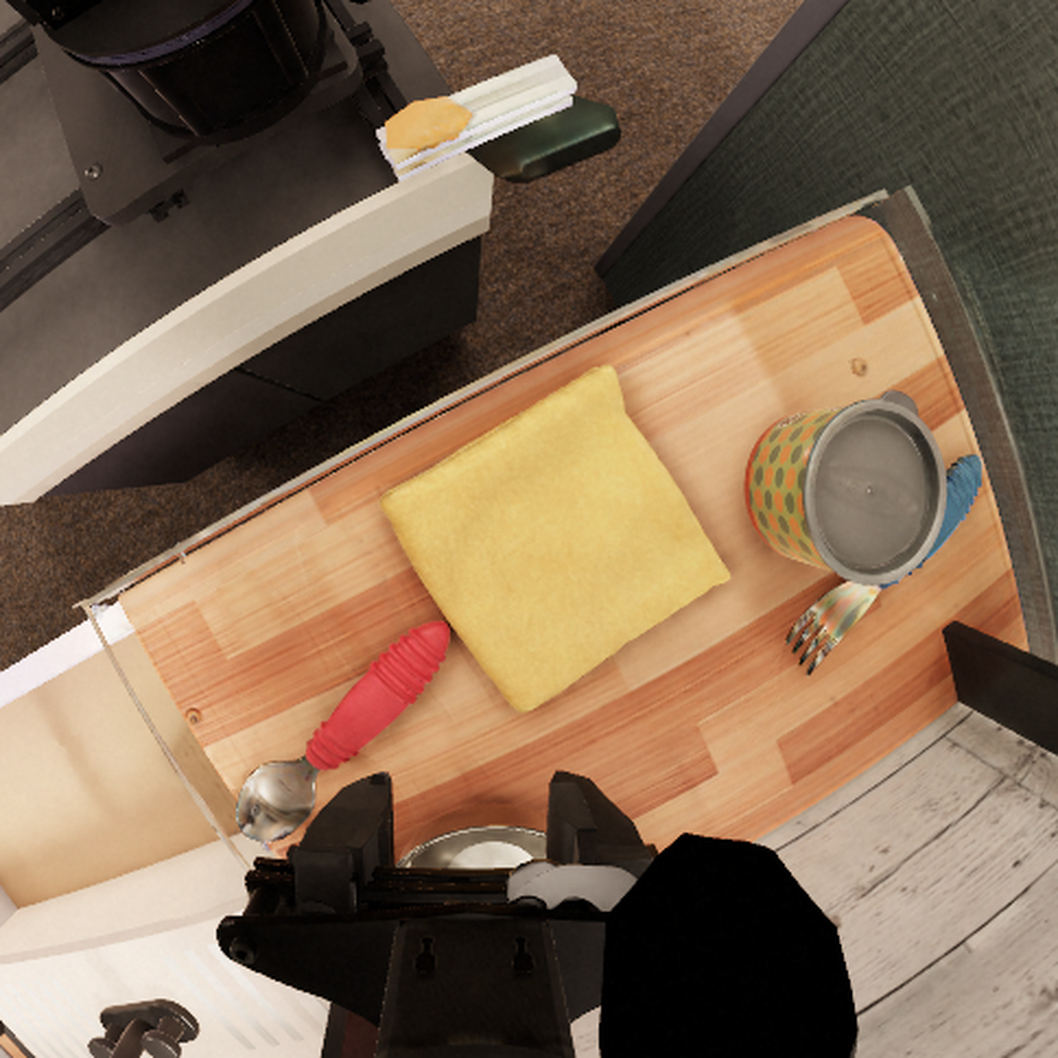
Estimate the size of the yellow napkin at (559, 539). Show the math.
True size ≈ 10.2 cm
Edge pixels: (441, 611), (670, 474)
Apparent size = √((670 − 441)² + (611 − 474)²) = 267 px
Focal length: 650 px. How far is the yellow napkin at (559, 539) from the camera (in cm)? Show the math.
Depth = focal length × true size ÷ apparent size = 650 × 10.2 ÷ 267 = 24.8 cm
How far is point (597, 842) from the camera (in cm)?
12.5
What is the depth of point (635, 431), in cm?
24.4
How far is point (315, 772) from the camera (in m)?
0.26
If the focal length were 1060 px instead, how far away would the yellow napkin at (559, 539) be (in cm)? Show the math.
Depth = focal length × true size ÷ apparent size = 1060 × 10.2 ÷ 267 = 40.5 cm
